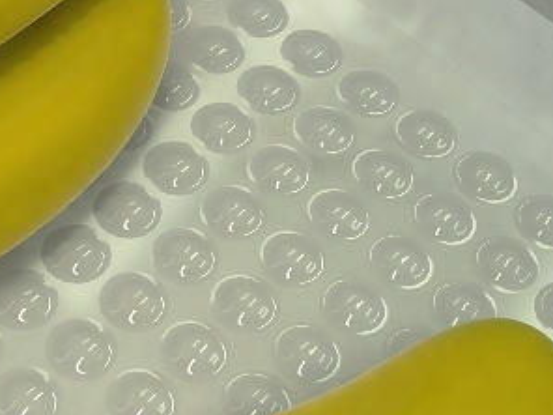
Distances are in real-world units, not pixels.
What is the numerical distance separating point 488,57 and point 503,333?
0.391ft

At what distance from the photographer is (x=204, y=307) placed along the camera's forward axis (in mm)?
362

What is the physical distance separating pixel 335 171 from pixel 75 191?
0.218 ft

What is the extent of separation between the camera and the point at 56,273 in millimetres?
361

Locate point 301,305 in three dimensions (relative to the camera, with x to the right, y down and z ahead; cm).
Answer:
(0.5, 2.1, 36.5)

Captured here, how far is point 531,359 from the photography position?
0.307 m

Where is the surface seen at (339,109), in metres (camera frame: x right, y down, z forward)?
(0.015, -0.023, 0.399)

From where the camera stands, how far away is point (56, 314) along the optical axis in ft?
1.166

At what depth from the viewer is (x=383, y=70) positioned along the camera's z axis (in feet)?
1.340

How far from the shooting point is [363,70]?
0.407 metres

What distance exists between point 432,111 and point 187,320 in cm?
8.5

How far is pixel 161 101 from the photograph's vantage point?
392 mm

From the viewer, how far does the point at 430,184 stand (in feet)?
1.279

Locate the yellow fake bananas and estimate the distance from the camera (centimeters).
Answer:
[55, 19], 35.7 centimeters
